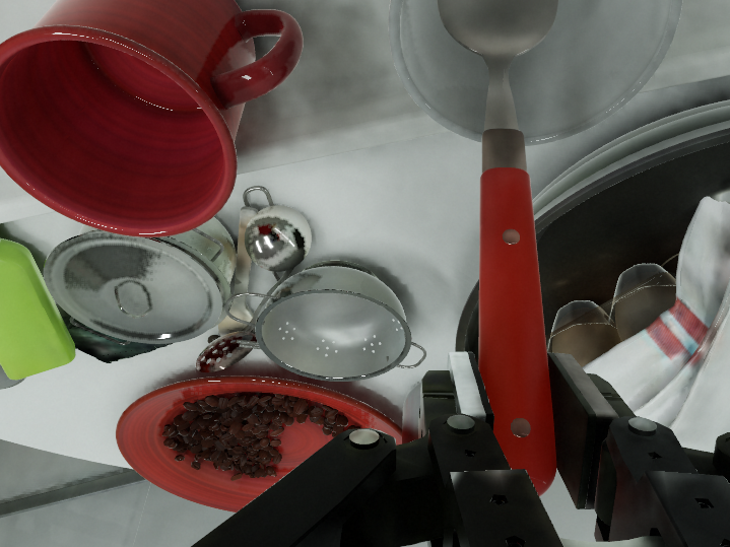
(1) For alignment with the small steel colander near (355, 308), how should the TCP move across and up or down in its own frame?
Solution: 2.1 inches to the left, 2.4 inches down.
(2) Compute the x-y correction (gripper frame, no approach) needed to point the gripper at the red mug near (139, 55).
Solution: 4.4 inches to the left, 3.4 inches up.
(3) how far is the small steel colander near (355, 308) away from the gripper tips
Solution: Approx. 10.6 inches.
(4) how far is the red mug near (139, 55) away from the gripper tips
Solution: Approx. 6.1 inches.
